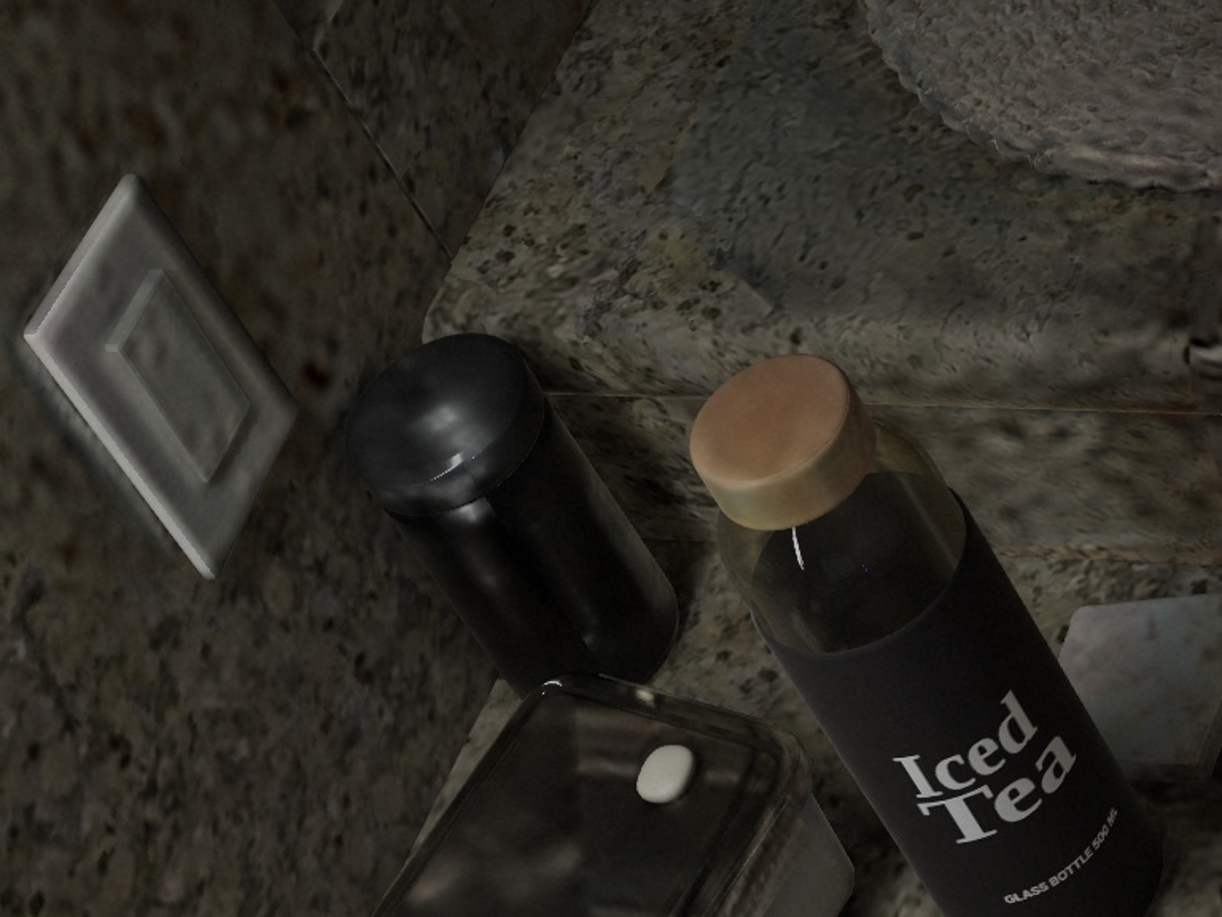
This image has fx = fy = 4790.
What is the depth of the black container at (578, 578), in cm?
159.7
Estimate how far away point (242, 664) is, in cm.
155.6
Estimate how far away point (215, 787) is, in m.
1.546
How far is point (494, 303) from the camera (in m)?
1.619
